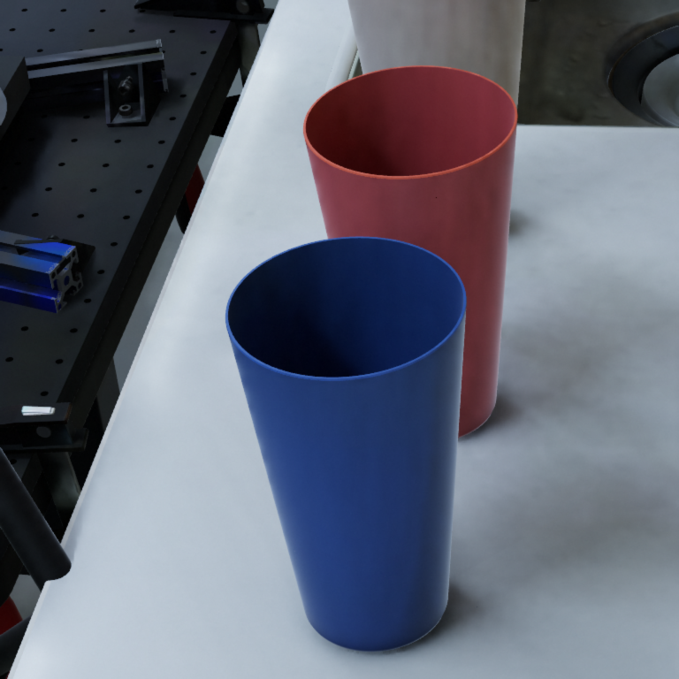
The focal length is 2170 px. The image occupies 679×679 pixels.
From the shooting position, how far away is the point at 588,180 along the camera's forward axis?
1150mm

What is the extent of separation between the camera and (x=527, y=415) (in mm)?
997

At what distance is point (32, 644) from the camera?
0.904 m

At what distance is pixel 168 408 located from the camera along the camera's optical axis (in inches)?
40.31

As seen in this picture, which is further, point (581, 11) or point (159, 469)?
point (581, 11)

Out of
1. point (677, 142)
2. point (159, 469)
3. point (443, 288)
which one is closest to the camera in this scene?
point (443, 288)

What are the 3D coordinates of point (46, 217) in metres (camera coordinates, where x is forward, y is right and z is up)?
(1.378, -0.186, 0.077)

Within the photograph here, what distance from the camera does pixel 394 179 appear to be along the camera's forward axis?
882 millimetres

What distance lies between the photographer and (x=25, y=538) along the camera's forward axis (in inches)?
36.63

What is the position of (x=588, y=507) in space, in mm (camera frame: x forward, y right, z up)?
(943, 108, -73)

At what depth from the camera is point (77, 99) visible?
4.869ft

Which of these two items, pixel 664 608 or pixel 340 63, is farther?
pixel 340 63

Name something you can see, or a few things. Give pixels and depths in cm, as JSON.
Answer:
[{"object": "blue cup", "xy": [368, 343], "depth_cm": 87.3}]

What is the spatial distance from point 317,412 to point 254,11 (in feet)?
2.692

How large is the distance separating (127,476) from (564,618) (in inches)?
8.59

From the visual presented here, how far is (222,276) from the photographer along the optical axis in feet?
3.635

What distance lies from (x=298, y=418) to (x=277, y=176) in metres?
0.401

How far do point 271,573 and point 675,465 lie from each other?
186 mm
